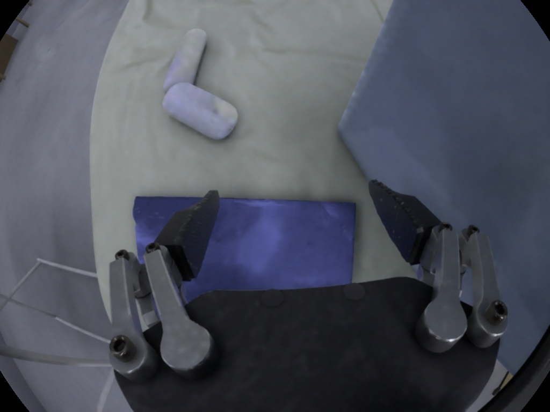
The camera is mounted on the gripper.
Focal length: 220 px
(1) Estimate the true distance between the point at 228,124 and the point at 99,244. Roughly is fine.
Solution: 28 cm
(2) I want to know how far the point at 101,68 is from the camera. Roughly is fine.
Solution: 26 cm
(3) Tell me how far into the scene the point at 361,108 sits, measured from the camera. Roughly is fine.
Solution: 16 cm
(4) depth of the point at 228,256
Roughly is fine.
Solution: 24 cm
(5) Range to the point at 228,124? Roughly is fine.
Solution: 23 cm
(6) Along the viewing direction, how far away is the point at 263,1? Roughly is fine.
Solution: 25 cm
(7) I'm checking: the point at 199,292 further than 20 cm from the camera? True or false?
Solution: true
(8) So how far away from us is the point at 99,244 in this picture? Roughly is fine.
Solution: 27 cm
